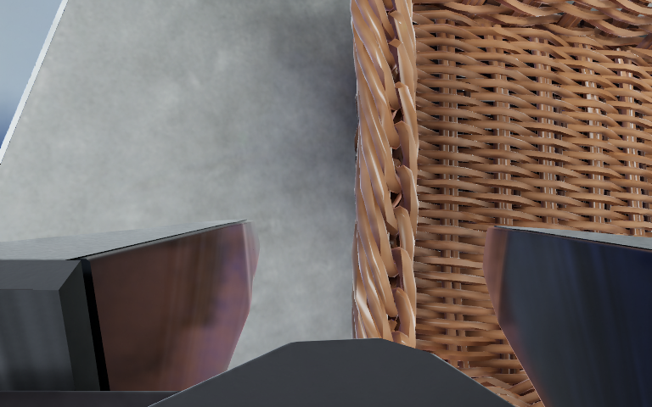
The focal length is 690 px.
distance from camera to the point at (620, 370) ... 8.2 centimetres
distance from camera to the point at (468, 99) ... 23.3 centimetres
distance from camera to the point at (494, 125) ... 23.6 centimetres
